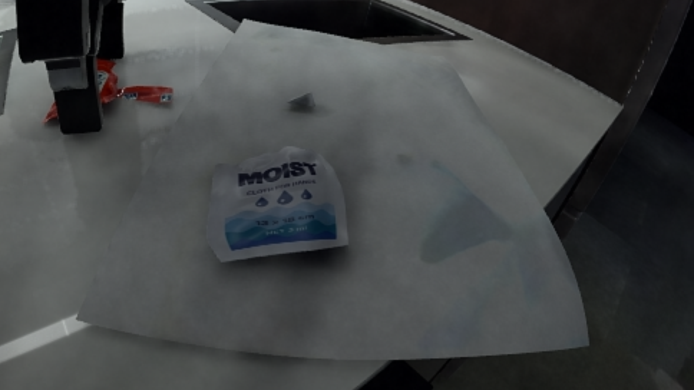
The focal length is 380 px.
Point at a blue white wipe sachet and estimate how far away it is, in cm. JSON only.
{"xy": [257, 208], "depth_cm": 12.4}
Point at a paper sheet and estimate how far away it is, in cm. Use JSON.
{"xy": [415, 139], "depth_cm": 19.8}
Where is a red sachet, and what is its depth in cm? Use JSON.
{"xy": [108, 93], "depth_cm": 16.4}
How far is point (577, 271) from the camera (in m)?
1.417
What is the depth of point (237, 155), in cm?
15.3
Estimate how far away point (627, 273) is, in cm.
147.0
